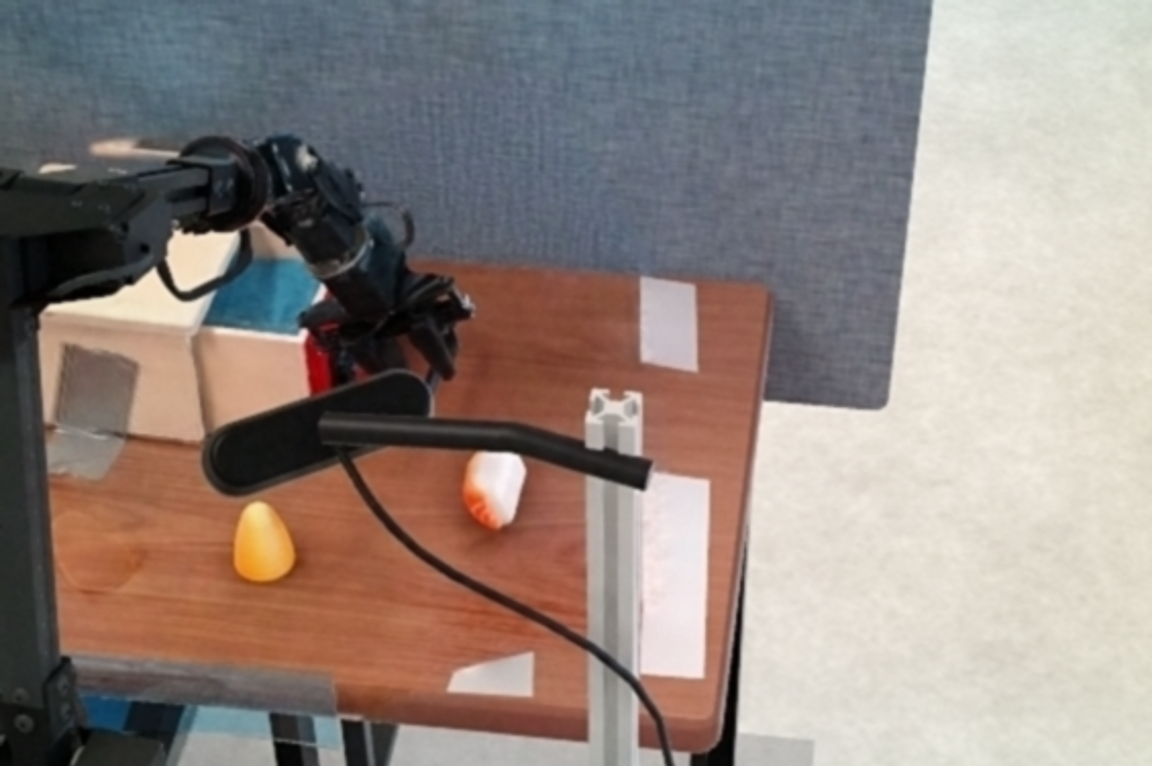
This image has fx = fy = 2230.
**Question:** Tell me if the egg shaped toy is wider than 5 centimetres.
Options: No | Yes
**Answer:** No

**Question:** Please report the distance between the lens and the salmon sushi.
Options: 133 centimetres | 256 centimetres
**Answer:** 133 centimetres

